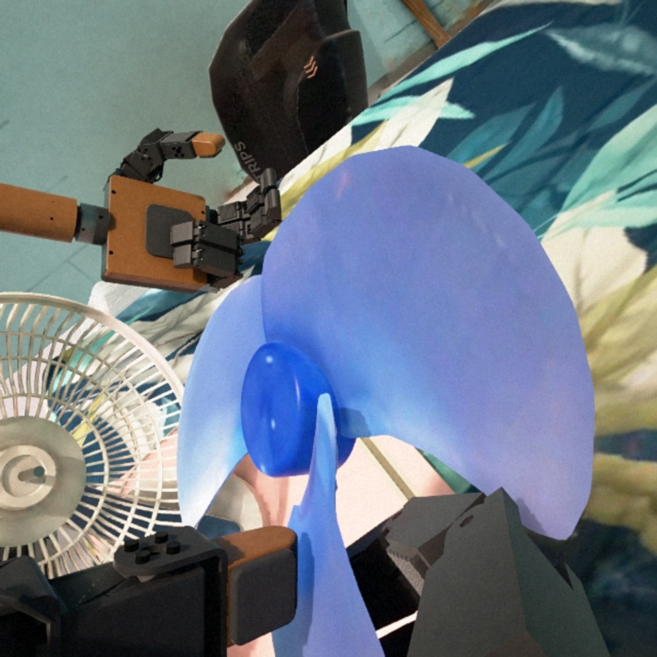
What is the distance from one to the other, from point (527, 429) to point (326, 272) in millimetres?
76

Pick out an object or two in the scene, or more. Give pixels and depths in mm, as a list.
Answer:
- blue fan blade [423,324]: 136 mm
- electric fan [29,466]: 399 mm

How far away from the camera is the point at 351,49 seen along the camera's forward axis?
1.25 m

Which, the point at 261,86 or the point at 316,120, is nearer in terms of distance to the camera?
the point at 261,86

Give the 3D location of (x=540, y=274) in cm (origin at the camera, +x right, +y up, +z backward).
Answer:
(4.5, 1.2, -10.9)

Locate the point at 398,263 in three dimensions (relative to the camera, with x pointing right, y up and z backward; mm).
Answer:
(19, 18, -139)

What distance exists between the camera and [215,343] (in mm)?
257

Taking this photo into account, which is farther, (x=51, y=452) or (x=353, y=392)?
(x=51, y=452)

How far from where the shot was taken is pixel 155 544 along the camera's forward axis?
0.14 m

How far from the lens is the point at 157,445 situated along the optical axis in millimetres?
492

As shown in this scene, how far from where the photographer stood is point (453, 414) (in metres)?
0.13

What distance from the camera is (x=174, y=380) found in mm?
486

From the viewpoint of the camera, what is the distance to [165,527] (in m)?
0.54

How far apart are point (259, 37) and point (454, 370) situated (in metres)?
1.14

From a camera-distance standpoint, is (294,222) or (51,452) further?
(51,452)

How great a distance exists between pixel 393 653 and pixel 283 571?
0.135 ft

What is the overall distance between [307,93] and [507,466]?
47.08 inches

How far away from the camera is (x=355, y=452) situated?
1.900ft
